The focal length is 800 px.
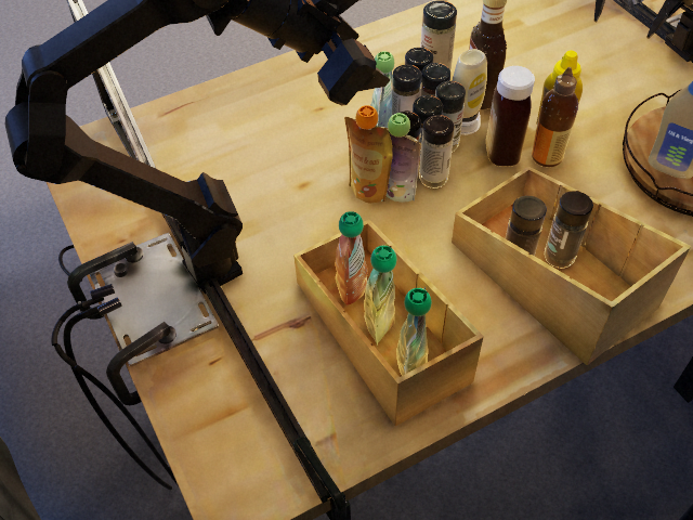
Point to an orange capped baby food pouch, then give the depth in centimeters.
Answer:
(363, 181), 117.9 centimeters

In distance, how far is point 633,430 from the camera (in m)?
1.840

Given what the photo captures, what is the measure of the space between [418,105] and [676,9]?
376 mm

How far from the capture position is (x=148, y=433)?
1859 millimetres

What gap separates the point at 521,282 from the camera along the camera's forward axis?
106.4cm

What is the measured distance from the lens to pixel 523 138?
1208mm

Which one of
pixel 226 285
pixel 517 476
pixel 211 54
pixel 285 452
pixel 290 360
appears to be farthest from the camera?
pixel 211 54

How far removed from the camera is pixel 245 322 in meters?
1.090

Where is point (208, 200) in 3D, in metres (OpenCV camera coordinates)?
(-0.174, -0.074, 1.005)

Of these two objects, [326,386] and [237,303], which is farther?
[237,303]

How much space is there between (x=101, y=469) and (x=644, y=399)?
1272mm

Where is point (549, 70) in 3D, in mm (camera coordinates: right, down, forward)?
(354, -329, 1391)

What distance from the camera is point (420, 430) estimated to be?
3.243ft

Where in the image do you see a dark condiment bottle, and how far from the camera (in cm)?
[510,148], 121.9 cm

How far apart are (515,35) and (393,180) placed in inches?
18.26

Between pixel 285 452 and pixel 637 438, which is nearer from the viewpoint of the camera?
pixel 285 452

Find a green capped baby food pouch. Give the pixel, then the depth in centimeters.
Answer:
(345, 258), 99.9 centimeters

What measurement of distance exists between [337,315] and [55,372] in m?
1.202

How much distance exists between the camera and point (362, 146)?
113.5 cm

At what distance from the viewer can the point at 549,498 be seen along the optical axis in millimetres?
1747

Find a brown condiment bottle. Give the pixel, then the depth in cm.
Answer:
[556, 105], 115.5 cm
